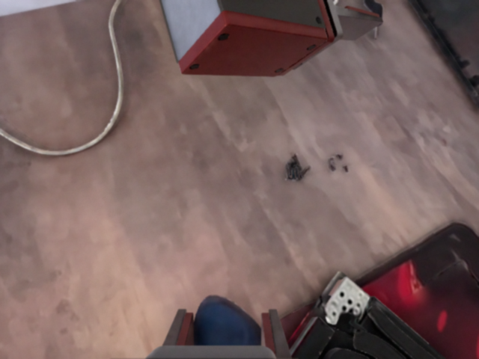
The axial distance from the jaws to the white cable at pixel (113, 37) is 15.0 cm.
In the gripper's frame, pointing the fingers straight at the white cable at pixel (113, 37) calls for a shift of 9.6 cm to the left and 15.9 cm up.
